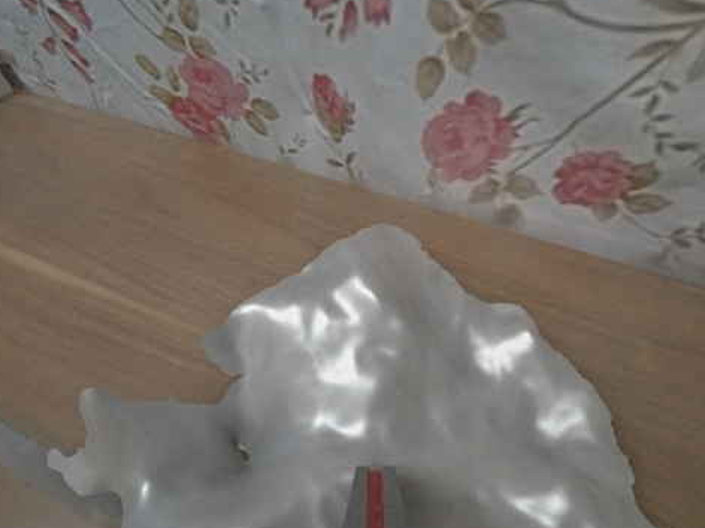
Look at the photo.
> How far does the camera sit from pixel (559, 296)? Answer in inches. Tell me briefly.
Close to 10.4 in.
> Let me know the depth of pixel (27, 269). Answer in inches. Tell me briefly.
Around 11.8 in.
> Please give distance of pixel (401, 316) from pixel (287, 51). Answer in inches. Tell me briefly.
Roughly 8.2 in.
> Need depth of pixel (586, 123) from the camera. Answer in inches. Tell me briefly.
I'd estimate 9.8 in.
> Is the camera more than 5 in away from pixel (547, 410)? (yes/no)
Yes.
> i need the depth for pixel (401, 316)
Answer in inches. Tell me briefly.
7.6 in or so.
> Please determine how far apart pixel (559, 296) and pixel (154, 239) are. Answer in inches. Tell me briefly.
Looks like 11.7 in.
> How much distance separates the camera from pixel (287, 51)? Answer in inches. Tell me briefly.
About 11.5 in.
